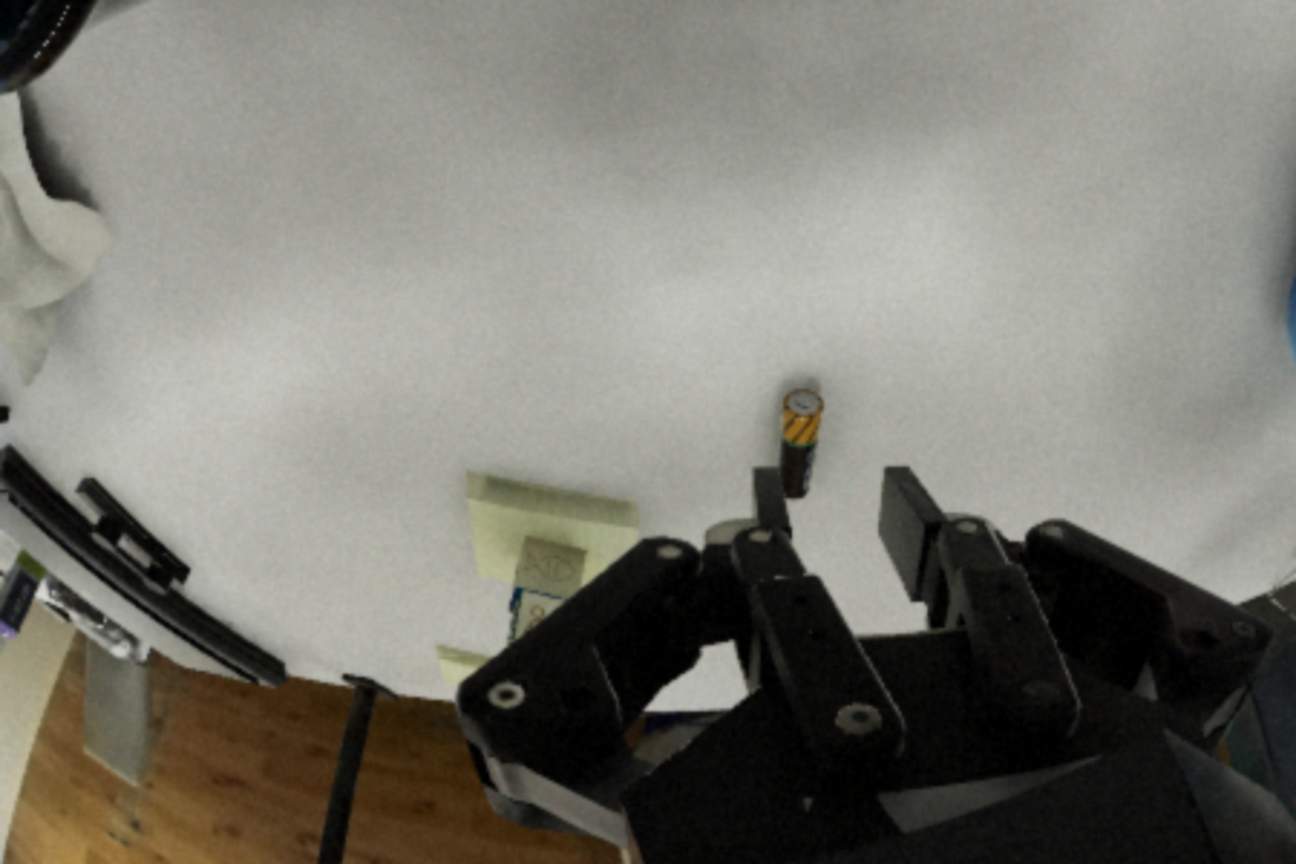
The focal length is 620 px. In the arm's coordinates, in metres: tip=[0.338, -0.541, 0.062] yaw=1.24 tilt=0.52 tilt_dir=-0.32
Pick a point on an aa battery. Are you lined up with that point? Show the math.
Aa battery: at (799, 462)
Spot straight below the gripper: (808, 357)
Gap right in the image ~ -0.002 m
Gap up in the image ~ -0.039 m
Image right, in the arm's axes = (cos(yaw), sin(yaw)) = (cos(1.24), sin(1.24)) = (0.325, 0.946)
Image up, in the arm's axes = (-sin(yaw), cos(yaw)) = (-0.946, 0.325)
Move = gap right * image right + gap up * image up = -0.002 * (0.325, 0.946) + (-0.039) * (-0.946, 0.325) = (0.036, -0.015) m
Goal = tip + move = (0.338, -0.541) + (0.036, -0.015) = (0.374, -0.556) m
Distance to move = sqrt(0.036**2 + (-0.015)**2) = 0.039 m
Lined up (within 0.02 m)? 0.039 >= 0.02, so no
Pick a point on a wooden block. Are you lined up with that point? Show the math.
Wooden block: at (565, 571)
Spot straight below the gripper: (808, 357)
Gap right in the image ~ -0.101 m
Gap up in the image ~ -0.107 m
Image right, in the arm's axes = (cos(yaw), sin(yaw)) = (cos(1.24), sin(1.24)) = (0.325, 0.946)
Image up, in the arm's axes = (-sin(yaw), cos(yaw)) = (-0.946, 0.325)
Move = gap right * image right + gap up * image up = -0.101 * (0.325, 0.946) + (-0.107) * (-0.946, 0.325) = (0.068, -0.130) m
Goal = tip + move = (0.338, -0.541) + (0.068, -0.130) = (0.406, -0.671) m
Distance to move = sqrt(0.068**2 + (-0.130)**2) = 0.147 m
Lined up (within 0.02 m)? 0.147 >= 0.02, so no
